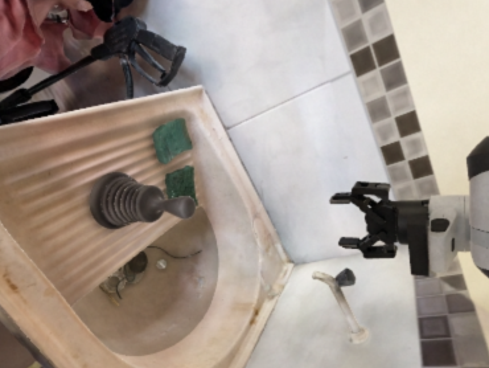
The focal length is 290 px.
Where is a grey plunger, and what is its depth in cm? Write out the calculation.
Pixel: (147, 205)
Endpoints: (90, 200), (193, 200)
Span in the image = 193 - 90 = 103 px
Real span ≈ 18.4 cm
Depth = focal length × real span / span in the image = 290 × 18.4 / 103 = 51.8 cm
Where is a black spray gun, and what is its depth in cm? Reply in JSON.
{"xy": [128, 44], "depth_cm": 68.3}
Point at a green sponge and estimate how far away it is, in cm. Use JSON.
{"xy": [175, 131], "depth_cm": 67.5}
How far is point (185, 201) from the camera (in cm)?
50.1
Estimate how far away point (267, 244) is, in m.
0.87
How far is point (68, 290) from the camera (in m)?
0.49
